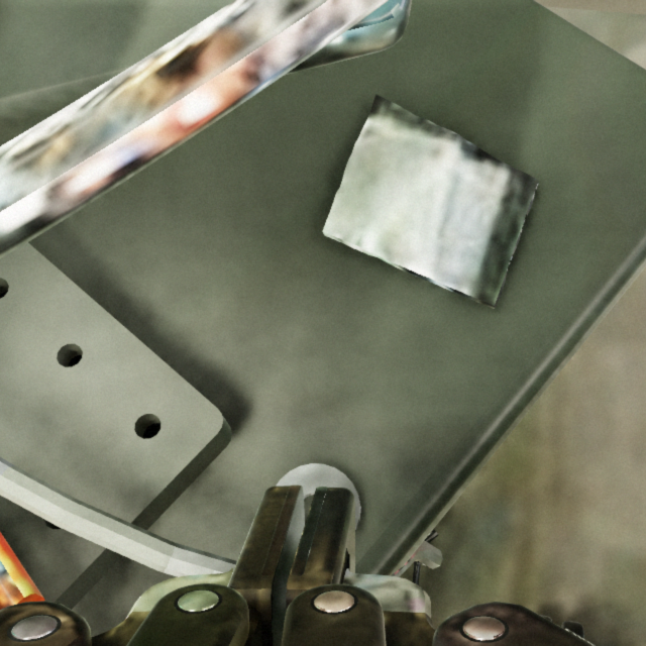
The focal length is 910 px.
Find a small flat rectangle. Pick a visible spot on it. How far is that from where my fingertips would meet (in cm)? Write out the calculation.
Where the fingertips would meet: at (312, 539), depth ≈ 15.7 cm
Small flat rectangle: at (412, 218), depth ≈ 22.5 cm
Ahead = object depth - fingertip depth = 22.5 - 15.7 = 6.8 cm
Right of the fingertips ≈ 1.7 cm
Down from the fingertips ≈ -6.3 cm
Straight-line distance = sqrt(ahead^2 + right^2 + down^2) = sqrt(6.8^2 + 1.7^2 + (-6.3)^2) = 9.4 cm
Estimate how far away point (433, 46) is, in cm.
25.1
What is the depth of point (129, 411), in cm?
19.8
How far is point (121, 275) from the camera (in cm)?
22.3
